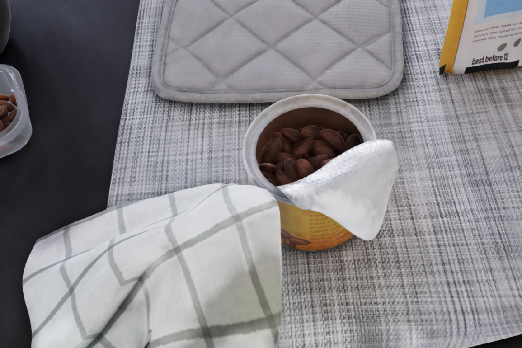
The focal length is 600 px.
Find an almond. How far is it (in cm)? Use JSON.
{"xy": [336, 144], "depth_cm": 40.1}
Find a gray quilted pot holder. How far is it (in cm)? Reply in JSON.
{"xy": [275, 48], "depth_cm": 50.6}
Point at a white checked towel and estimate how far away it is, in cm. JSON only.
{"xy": [167, 331], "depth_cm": 31.0}
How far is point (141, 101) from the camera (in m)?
0.491
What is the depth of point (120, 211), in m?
0.415
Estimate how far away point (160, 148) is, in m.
0.461
